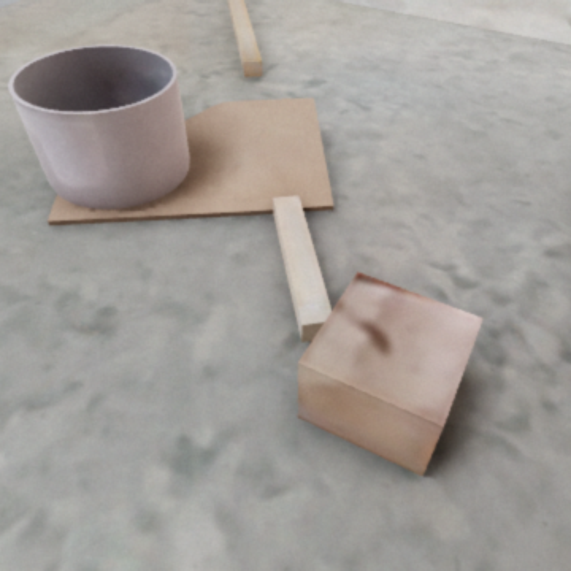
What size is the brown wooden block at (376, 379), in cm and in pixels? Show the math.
Real size ≈ 6.1 cm
Opposite edges: (352, 444), (409, 292)
Apparent size = √((409 − 352)² + (444 − 292)²) = 162 px
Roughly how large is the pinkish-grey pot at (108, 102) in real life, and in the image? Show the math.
Real size ≈ 7.4 cm
Opposite edges: (30, 138), (183, 114)
Apparent size = √((183 − 30)² + (138 − 114)²) = 155 px
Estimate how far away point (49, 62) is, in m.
0.28
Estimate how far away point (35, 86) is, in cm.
27.1
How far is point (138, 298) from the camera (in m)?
0.24
